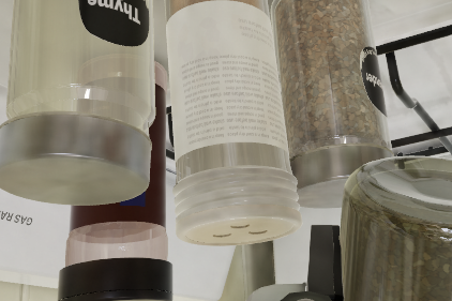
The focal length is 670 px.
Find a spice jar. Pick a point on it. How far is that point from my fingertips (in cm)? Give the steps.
Where the fingertips would meet: pixel (422, 262), depth ≈ 16.7 cm
Spice jar: pixel (102, 25), depth ≈ 20.0 cm
Ahead = object depth − fingertip depth = 20.0 − 16.7 = 3.3 cm
Right of the fingertips ≈ -9.1 cm
Down from the fingertips ≈ -6.3 cm
Total distance = √(ahead² + right² + down²) = √(3.3² + (-9.1)² + (-6.3)²) = 11.5 cm
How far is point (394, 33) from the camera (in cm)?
34.0
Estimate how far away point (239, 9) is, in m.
0.251
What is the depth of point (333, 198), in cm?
27.1
